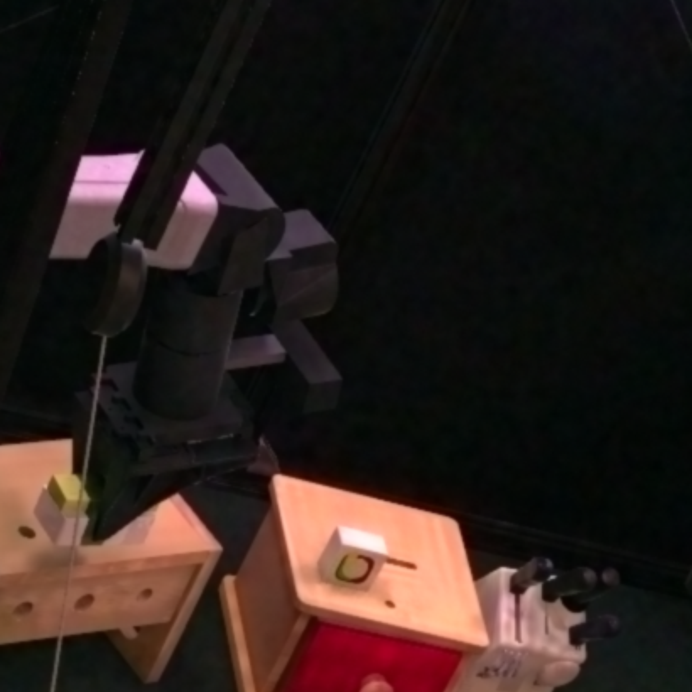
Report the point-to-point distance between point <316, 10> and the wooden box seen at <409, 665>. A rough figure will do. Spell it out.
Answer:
forty-seven centimetres
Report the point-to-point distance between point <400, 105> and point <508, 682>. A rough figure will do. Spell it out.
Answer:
forty-three centimetres
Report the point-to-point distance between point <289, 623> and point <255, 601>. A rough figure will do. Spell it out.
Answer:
eight centimetres
